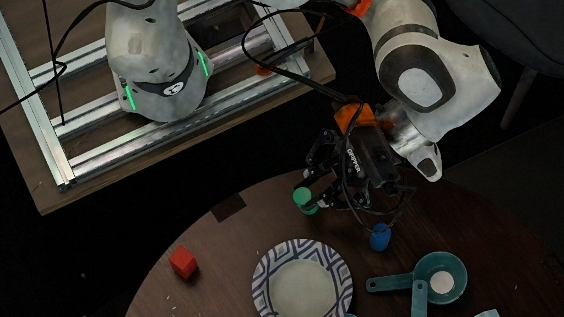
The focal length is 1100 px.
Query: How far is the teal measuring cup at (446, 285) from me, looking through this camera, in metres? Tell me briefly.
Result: Looks like 1.70 m.
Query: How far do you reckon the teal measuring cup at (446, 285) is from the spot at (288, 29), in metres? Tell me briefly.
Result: It's about 0.67 m.
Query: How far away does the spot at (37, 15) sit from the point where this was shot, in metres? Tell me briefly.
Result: It's 2.16 m away.
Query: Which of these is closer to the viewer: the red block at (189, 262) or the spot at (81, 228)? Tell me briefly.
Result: The red block at (189, 262) is closer to the camera.
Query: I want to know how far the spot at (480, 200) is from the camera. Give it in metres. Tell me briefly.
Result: Its depth is about 1.75 m.
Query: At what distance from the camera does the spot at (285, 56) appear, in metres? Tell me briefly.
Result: 2.05 m or so.
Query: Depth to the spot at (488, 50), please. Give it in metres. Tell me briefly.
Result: 3.04 m, roughly.
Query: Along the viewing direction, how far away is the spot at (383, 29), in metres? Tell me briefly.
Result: Close to 1.51 m.
